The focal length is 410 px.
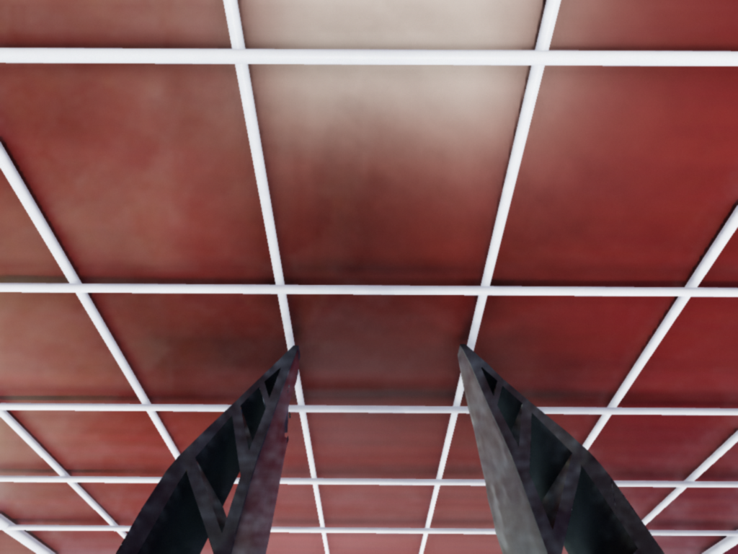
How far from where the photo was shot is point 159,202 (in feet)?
0.285

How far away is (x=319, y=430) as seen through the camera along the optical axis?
0.471 ft

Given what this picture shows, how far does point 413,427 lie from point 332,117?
108mm

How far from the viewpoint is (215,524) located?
0.068 metres

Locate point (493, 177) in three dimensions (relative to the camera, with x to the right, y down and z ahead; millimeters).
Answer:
(25, -20, 83)

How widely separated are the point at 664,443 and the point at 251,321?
152mm

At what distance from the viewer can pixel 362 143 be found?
79mm

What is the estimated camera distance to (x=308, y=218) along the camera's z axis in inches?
3.51

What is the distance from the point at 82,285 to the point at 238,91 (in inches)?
2.42

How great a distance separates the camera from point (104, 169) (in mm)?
82

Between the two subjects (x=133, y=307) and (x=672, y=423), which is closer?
(x=133, y=307)

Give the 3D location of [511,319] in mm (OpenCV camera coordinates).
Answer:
(38, 11, 108)

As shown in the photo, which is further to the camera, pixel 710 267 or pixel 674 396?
pixel 674 396

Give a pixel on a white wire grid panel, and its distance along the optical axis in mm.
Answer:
[160,54], 65 mm

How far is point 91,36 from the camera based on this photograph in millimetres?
68

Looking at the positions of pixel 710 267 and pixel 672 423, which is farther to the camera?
pixel 672 423

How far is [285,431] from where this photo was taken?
9.9 cm

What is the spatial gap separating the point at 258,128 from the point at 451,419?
10.6 cm
